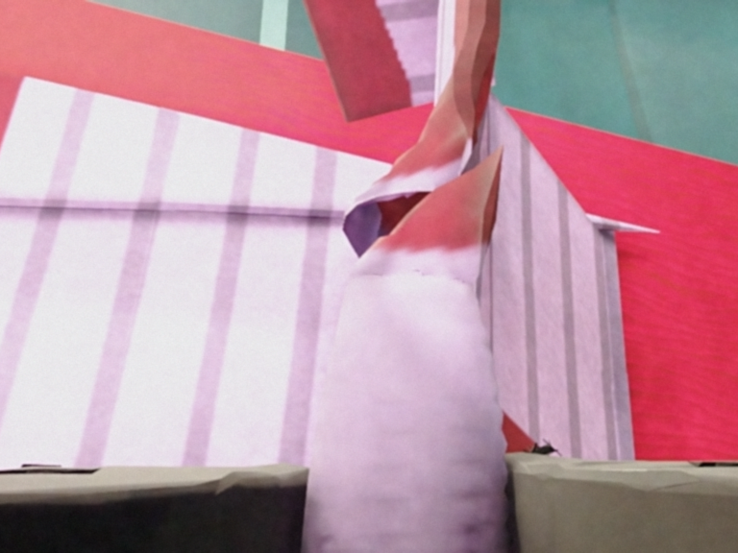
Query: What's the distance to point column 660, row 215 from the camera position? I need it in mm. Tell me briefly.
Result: The estimated depth of point column 660, row 215 from the camera is 428 mm.
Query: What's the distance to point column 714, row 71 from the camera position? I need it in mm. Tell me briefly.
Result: The estimated depth of point column 714, row 71 from the camera is 638 mm.
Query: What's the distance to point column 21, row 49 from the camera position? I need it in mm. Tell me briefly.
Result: The estimated depth of point column 21, row 49 from the camera is 386 mm.
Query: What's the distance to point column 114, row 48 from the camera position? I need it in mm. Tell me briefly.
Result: The estimated depth of point column 114, row 48 from the camera is 399 mm.
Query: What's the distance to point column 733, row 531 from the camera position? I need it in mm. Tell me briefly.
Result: The estimated depth of point column 733, row 531 from the camera is 27 mm.
